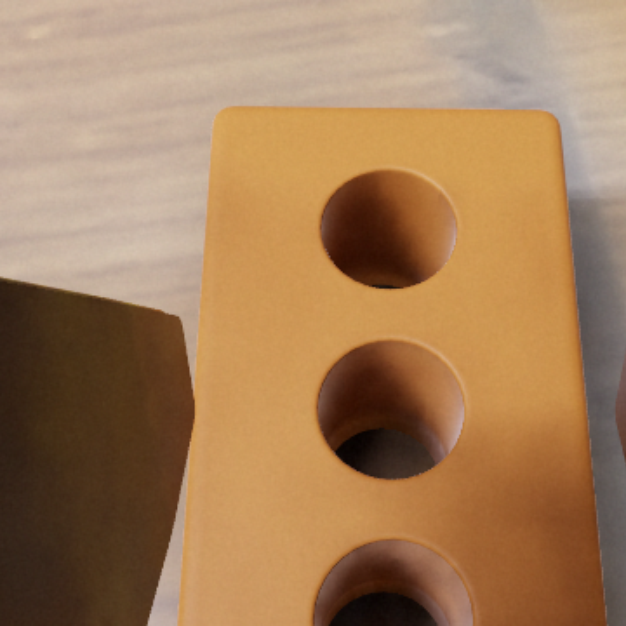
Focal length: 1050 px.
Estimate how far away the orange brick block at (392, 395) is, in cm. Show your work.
Actual span ≈ 7.4 cm
Endpoints: (392, 108), (392, 592)
Span in pixels = 592 - 108 = 484 px
Distance from the camera = focal length * actual span / span in pixels = 1050 * 7.4 / 484 = 16.1 cm
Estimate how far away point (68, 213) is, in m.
0.199
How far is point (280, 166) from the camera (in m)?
0.158
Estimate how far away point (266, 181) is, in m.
0.156
